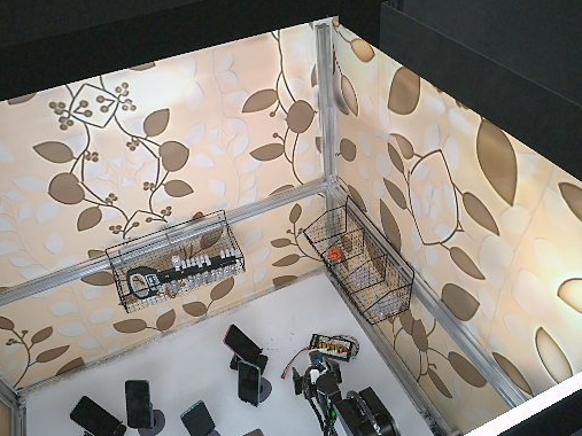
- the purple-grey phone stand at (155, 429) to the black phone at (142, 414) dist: 9 centimetres
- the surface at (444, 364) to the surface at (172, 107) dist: 99 centimetres
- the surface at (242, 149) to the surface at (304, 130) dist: 20 centimetres
